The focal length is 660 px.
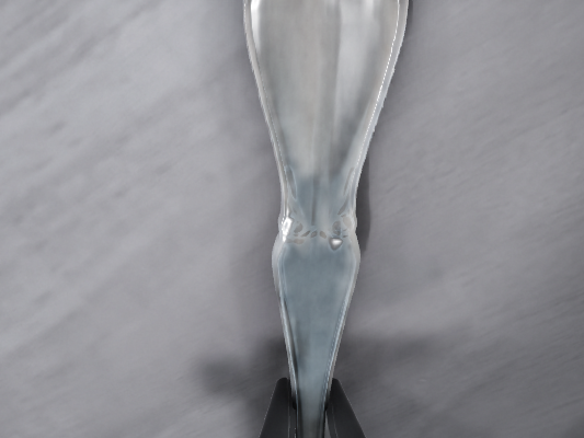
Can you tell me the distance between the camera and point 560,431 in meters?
0.135

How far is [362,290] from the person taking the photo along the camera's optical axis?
116 mm

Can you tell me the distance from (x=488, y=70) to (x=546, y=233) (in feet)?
0.102

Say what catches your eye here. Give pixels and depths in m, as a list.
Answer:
- silver fork (310,108): 0.081 m

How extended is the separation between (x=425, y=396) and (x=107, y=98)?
0.083 meters

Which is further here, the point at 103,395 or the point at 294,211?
the point at 103,395

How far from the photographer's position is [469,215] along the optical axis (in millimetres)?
107

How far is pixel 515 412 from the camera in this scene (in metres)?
0.132

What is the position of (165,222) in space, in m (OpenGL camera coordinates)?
(-0.021, -0.001, -0.109)

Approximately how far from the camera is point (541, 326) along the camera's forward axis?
0.393ft

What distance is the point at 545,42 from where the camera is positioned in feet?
0.300

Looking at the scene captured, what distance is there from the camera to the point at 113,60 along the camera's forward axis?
9.3cm

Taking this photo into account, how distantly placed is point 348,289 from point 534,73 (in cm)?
4.0

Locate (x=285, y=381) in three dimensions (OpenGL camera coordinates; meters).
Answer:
(-0.001, -0.029, -0.116)

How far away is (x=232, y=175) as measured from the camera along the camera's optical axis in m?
0.104

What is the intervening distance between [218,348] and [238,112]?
0.049m

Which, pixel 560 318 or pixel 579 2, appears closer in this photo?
pixel 579 2

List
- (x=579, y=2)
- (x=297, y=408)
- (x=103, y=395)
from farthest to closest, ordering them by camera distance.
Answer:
(x=103, y=395), (x=297, y=408), (x=579, y=2)
